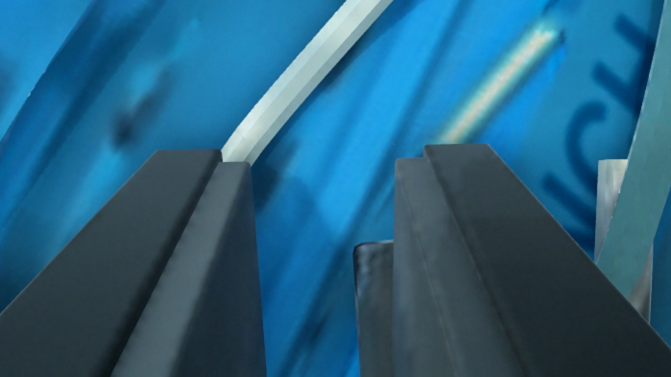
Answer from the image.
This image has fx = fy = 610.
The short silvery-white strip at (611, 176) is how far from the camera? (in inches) 2.7 in
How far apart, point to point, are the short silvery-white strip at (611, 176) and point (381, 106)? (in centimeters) 2.8 cm
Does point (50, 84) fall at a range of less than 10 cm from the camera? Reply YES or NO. YES
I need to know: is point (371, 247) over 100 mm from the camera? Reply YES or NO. NO
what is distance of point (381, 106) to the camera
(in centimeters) 7.4 cm
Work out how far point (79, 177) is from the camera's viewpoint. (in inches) 2.9 in
